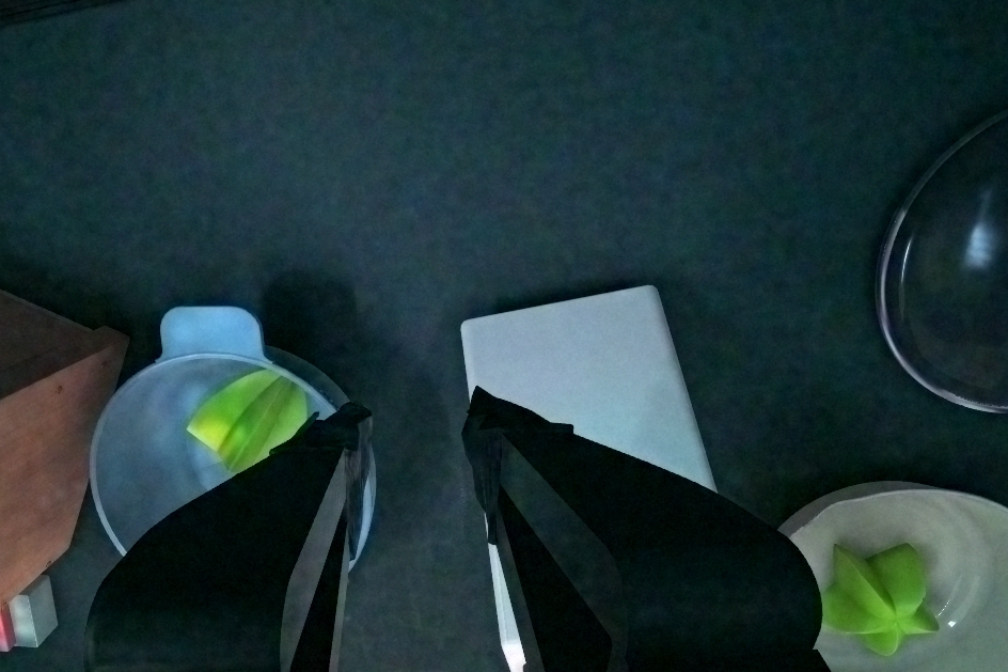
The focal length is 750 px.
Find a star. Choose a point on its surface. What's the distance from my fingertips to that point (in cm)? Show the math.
Where the fingertips would meet: pixel (416, 407), depth ≈ 14.9 cm
Star: pixel (859, 598), depth ≈ 32.3 cm
Forward = object depth - fingertip depth = 32.3 - 14.9 = 17.4 cm
Right of the fingertips ≈ 19.6 cm
Down from the fingertips ≈ 7.9 cm
Distance = sqrt(forward^2 + right^2 + down^2) = sqrt(17.4^2 + 19.6^2 + 7.9^2) = 27.4 cm
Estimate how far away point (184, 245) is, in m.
0.328
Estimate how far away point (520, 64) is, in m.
0.287
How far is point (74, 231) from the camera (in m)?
0.332
